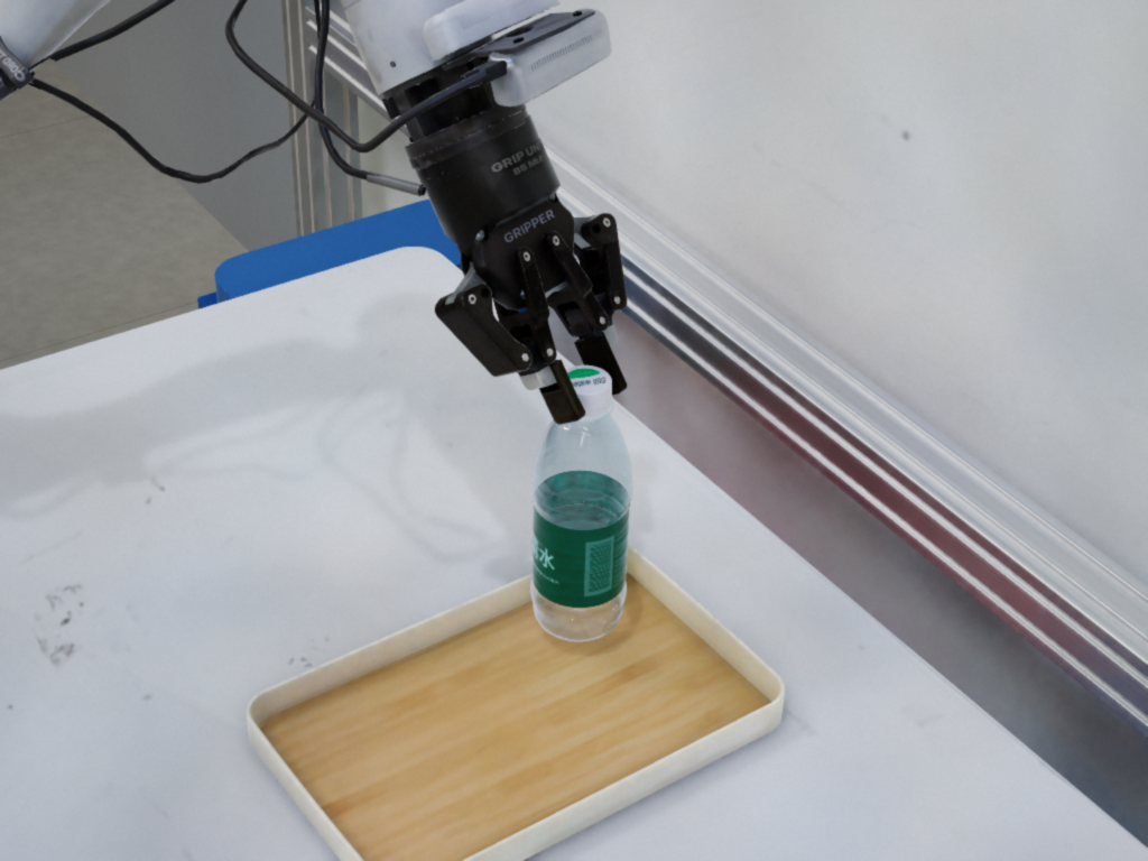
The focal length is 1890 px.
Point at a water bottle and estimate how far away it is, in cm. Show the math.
Pixel: (568, 529)
Edges: (532, 519), (628, 520)
Size in the image = √((628 − 532)² + (520 − 519)²) = 96 px
Physical size ≈ 6.0 cm
Distance from the camera = focal length × physical size / size in the image = 1890 × 6.0 / 96 = 118.1 cm
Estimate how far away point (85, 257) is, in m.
2.686
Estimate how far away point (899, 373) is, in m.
1.530
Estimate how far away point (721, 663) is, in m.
1.240
